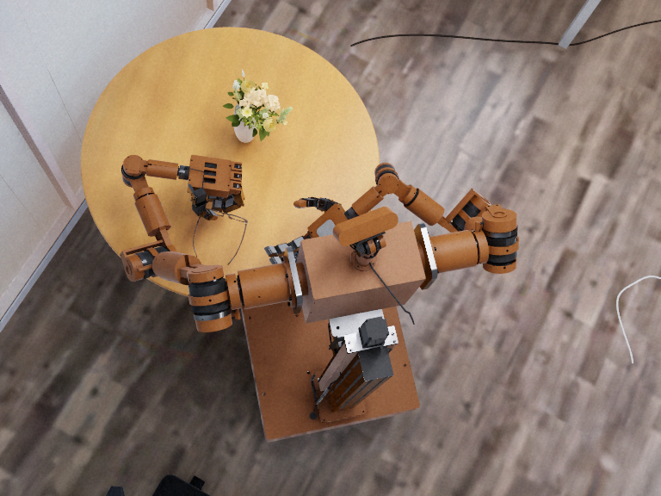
camera-nearest of the spot at pixel x=98, y=290 and the flower bouquet located at x=256, y=96 ... The flower bouquet located at x=256, y=96.
the spot at pixel x=463, y=237 depth from viewpoint ... 217 cm.
the spot at pixel x=491, y=164 to the flower bouquet located at x=256, y=96 straight line ... 151 cm.
Euclidean distance the spot at pixel x=98, y=290 to the spot at pixel x=254, y=112 ... 121 cm.
